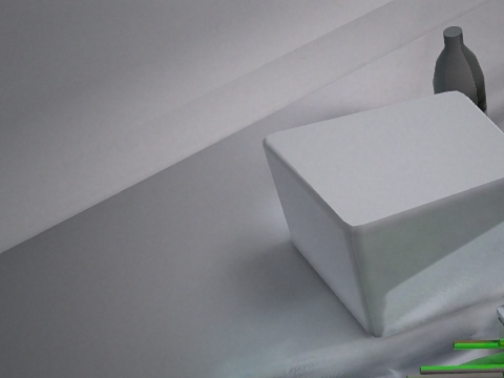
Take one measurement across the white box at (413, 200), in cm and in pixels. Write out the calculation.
Real size ≈ 29.4 cm
Edge pixels: (384, 106), (449, 313)
Size in pixels = sqrt((449 - 384)^2 + (313 - 106)^2) = 217 px
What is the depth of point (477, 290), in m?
1.247
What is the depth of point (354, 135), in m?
1.245
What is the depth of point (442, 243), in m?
1.170
